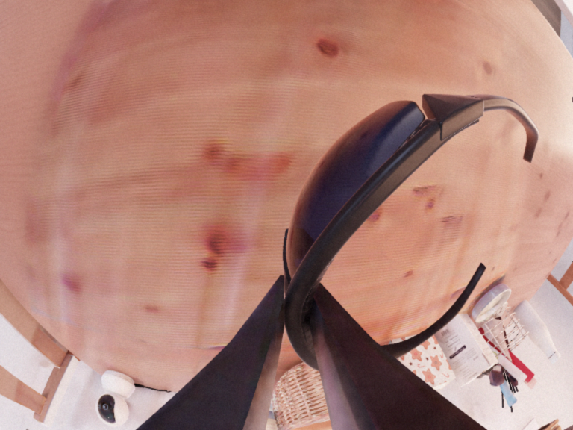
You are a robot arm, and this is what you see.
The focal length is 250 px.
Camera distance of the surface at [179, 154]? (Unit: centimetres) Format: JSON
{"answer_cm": 16.4}
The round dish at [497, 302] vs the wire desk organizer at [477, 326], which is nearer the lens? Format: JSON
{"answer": "round dish"}
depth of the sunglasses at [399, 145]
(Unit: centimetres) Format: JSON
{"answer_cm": 5.2}
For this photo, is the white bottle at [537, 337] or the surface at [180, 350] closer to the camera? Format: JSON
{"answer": "surface at [180, 350]"}
